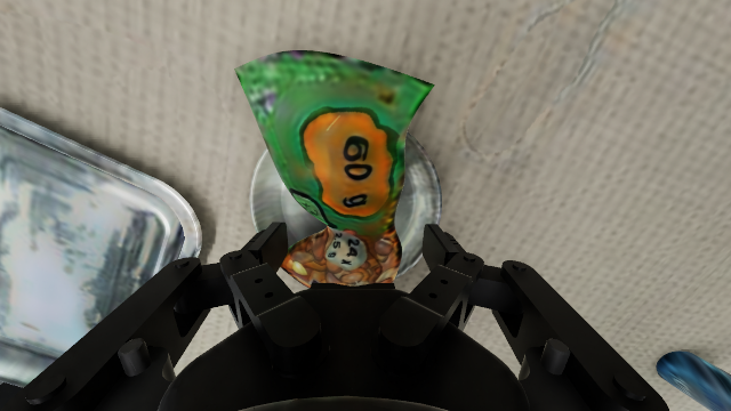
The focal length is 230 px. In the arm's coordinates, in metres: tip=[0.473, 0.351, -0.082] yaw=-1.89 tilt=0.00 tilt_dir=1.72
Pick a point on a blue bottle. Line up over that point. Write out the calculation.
Blue bottle: at (698, 371)
Spot straight below the gripper: (356, 230)
Gap right in the picture ≈ 0.338 m
Gap up in the picture ≈ -0.154 m
Picture right, in the arm's axes = (cos(yaw), sin(yaw)) = (cos(-1.89), sin(-1.89)) = (-0.314, -0.949)
Picture up, in the arm's axes = (-sin(yaw), cos(yaw)) = (0.949, -0.314)
Move = gap right × picture right + gap up × picture up = 0.338 × (-0.314, -0.949) + (-0.154) × (0.949, -0.314) = (-0.252, -0.272) m
Goal = tip + move = (0.473, 0.351) + (-0.252, -0.272) = (0.221, 0.079) m
Distance to move = √((-0.252)² + (-0.272)²) = 0.371 m
Already lined up (within 0.02 m)? 0.371 ≥ 0.02, so no
